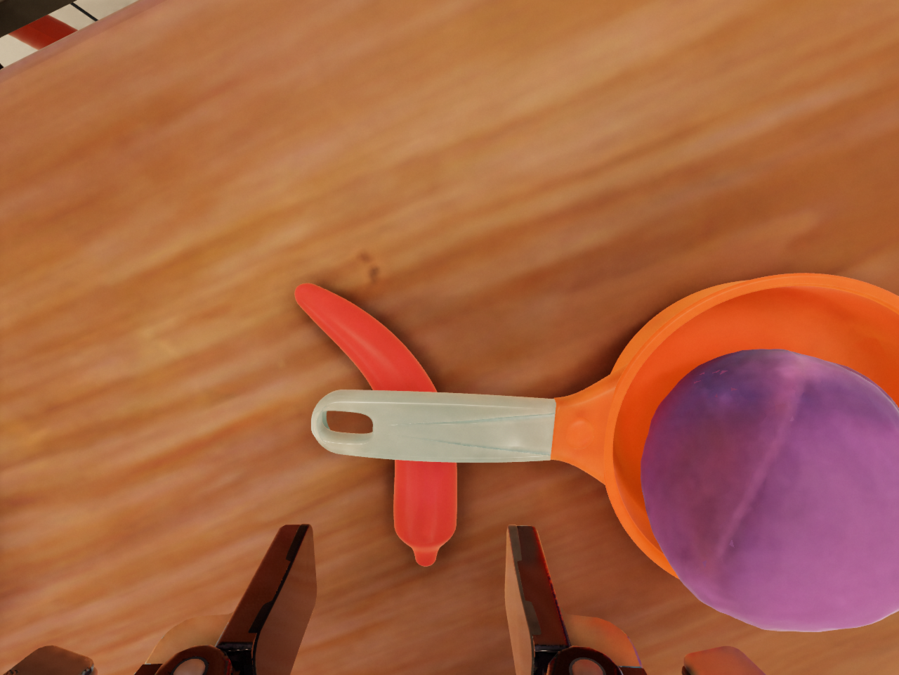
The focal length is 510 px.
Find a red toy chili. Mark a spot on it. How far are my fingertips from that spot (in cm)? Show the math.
Where the fingertips would meet: pixel (410, 552), depth ≈ 12.5 cm
Red toy chili: pixel (393, 365), depth ≈ 14.1 cm
Ahead = object depth − fingertip depth = 14.1 − 12.5 = 1.6 cm
Right of the fingertips ≈ -0.6 cm
Down from the fingertips ≈ -4.5 cm
Distance = √(ahead² + right² + down²) = √(1.6² + (-0.6)² + (-4.5)²) = 4.8 cm
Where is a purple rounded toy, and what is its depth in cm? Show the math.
Pixel: (751, 544)
Edges: (769, 349), (769, 630)
Span in the image = 630 − 349 = 281 px
True span ≈ 6.3 cm
Depth = focal length × true span ÷ span in the image = 510 × 6.3 ÷ 281 = 11.4 cm
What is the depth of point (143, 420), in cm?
16.2
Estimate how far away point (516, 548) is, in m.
0.110
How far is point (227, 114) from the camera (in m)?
0.142
